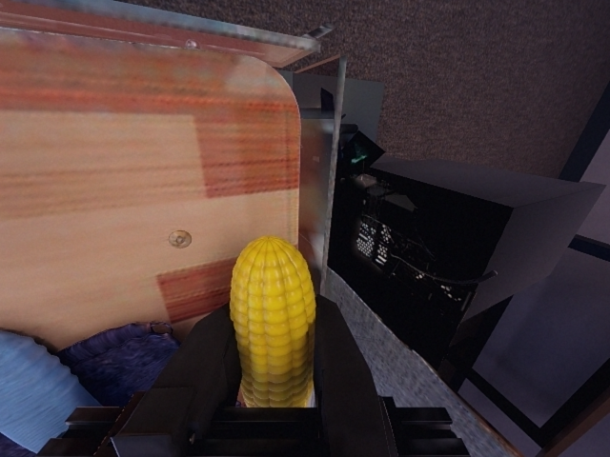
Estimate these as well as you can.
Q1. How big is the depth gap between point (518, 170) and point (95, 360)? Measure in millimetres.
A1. 1144

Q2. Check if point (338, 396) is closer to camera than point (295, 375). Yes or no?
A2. yes

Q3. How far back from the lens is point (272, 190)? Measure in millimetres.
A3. 99

